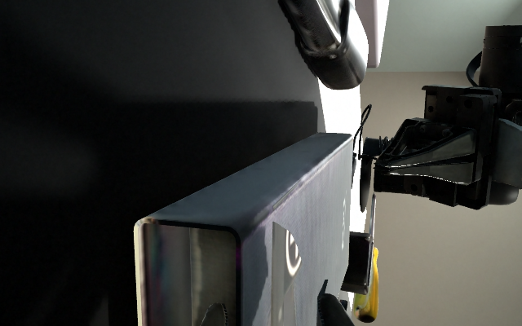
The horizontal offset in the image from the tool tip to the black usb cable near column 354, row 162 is 0.099 meters to the right.
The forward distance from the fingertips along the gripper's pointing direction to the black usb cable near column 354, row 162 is 0.313 meters.
